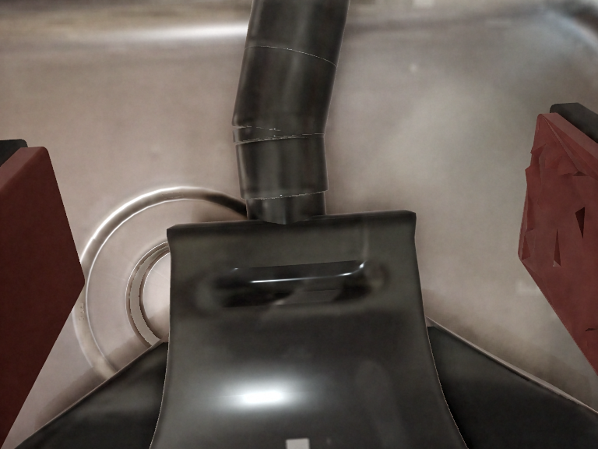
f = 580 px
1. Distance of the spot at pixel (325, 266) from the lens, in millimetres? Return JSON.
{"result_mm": 222}
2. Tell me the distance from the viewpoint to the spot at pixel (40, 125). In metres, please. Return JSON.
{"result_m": 0.270}
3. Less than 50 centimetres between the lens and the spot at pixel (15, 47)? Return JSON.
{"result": true}
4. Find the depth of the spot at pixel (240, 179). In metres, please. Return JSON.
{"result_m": 0.234}
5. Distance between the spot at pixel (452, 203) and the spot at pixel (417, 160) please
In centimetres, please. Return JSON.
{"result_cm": 2.5}
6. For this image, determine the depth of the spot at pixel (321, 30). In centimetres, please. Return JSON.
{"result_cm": 21.9}
